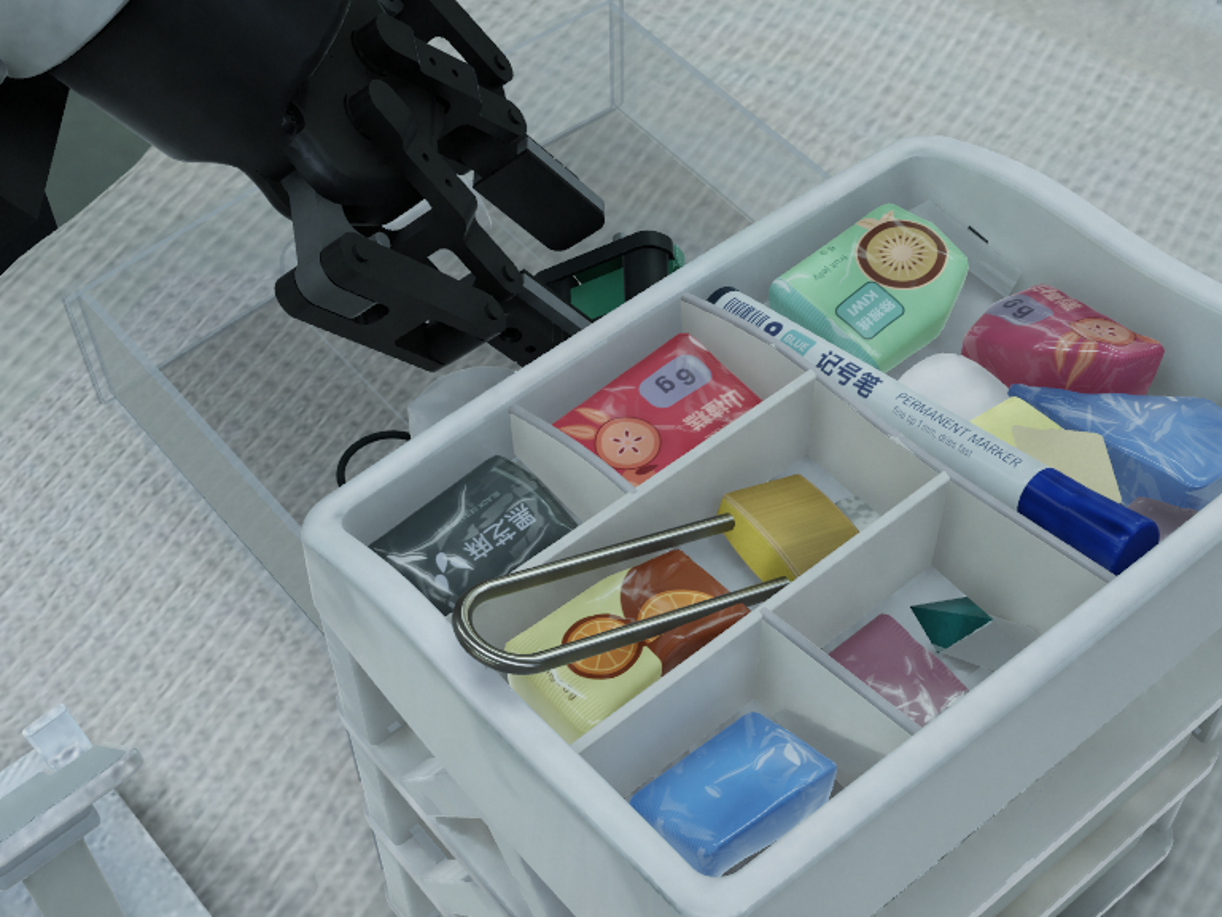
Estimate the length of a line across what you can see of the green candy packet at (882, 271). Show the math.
True size ~ 3.9 cm
Opposite edges: (851, 226), (931, 340)
Size in the image = sqrt((931 - 851)**2 + (340 - 226)**2) = 139 px
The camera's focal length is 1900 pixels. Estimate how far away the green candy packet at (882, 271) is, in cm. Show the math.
Distance = focal length * true size / size in the image = 1900 * 3.9 / 139 = 53.3 cm
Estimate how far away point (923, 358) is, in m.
0.512
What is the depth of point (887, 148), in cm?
52.8
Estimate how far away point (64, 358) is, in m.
0.762
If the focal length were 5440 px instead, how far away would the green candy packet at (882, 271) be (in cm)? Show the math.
Distance = focal length * true size / size in the image = 5440 * 3.9 / 139 = 152.6 cm
